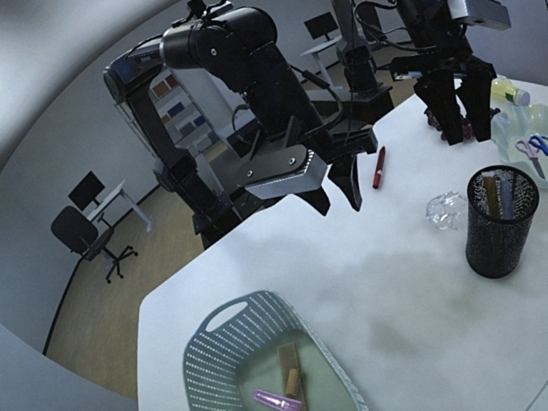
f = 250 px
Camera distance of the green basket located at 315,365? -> 25.2 cm
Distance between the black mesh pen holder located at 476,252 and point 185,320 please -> 48.5 cm
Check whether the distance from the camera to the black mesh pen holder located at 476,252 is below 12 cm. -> nope
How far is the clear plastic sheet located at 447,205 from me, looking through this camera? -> 28.6 cm
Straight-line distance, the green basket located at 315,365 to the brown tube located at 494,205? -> 27.7 cm
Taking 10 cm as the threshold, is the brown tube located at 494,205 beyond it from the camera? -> yep
